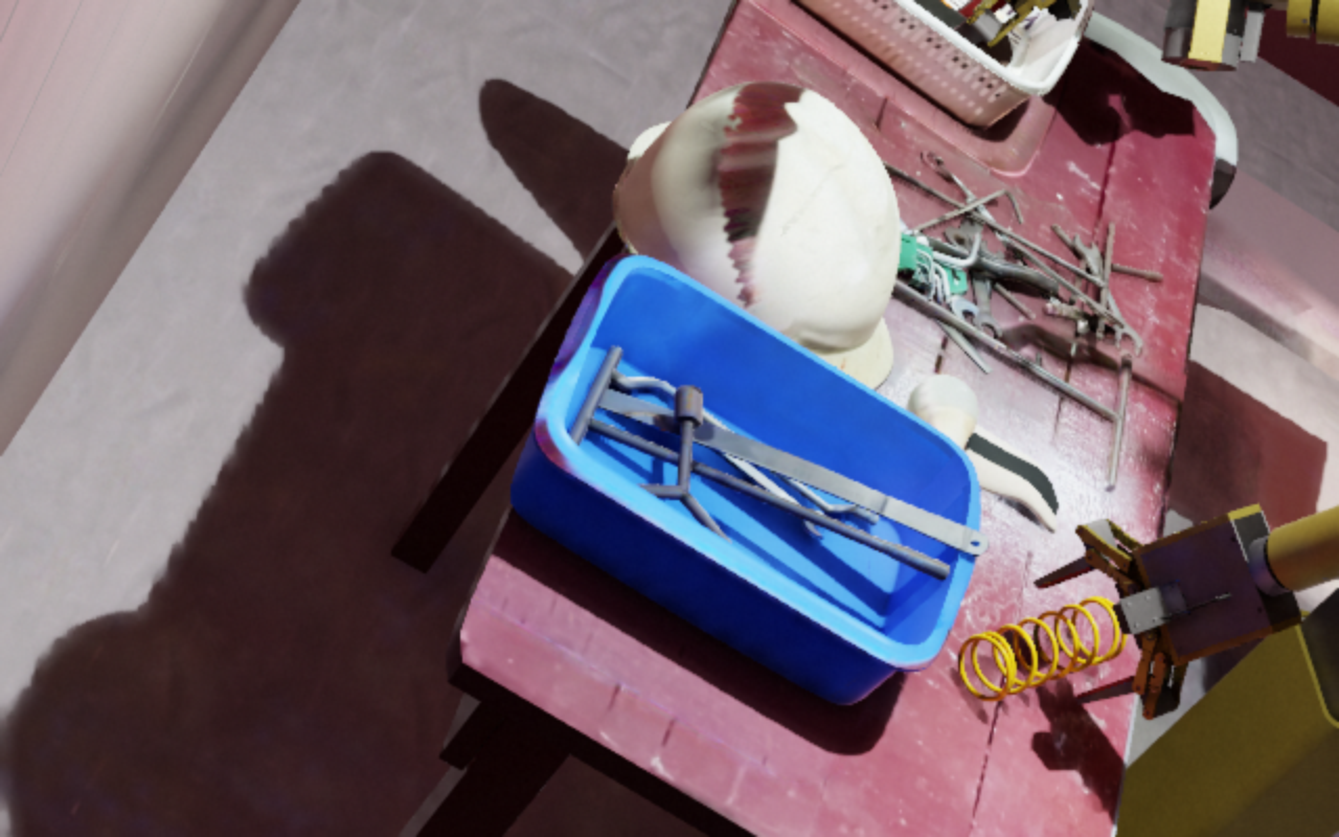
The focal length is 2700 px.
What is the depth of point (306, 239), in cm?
354.2
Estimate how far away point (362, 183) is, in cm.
367.1
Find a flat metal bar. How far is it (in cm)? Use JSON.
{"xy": [735, 442], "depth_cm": 203.0}
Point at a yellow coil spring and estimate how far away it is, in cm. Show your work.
Pixel: (999, 639)
Edges: (1031, 617), (1051, 679)
Size in the image = √((1051 - 1031)² + (679 - 617)²) = 65 px
True size ≈ 5.0 cm
Depth = focal length × true size / size in the image = 2700 × 5.0 / 65 = 207.7 cm
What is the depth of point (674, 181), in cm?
213.9
